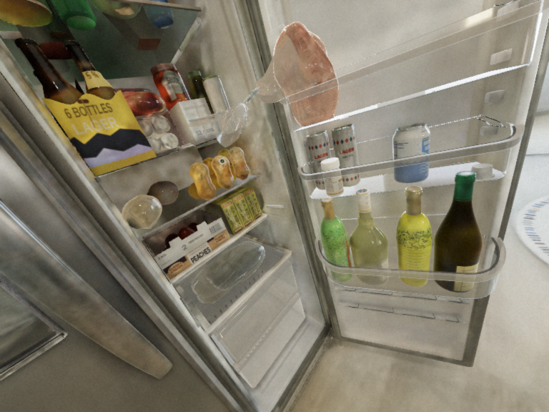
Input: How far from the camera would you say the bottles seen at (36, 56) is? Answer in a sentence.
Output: The distance from the camera to the bottles seen at (36, 56) is 33.3 centimetres.
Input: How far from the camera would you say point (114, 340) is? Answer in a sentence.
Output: The distance from the camera to point (114, 340) is 24.4 centimetres.
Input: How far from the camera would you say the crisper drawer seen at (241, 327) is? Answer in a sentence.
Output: The distance from the camera to the crisper drawer seen at (241, 327) is 67.6 centimetres.
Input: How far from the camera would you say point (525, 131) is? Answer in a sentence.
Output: The distance from the camera to point (525, 131) is 35.3 centimetres.
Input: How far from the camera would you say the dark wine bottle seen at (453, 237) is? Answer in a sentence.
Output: The distance from the camera to the dark wine bottle seen at (453, 237) is 38.5 centimetres.
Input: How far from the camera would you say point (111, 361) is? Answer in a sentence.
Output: The distance from the camera to point (111, 361) is 27.4 centimetres.
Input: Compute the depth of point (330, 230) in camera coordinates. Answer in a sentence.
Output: Measured from the camera, point (330, 230) is 47.7 centimetres away.
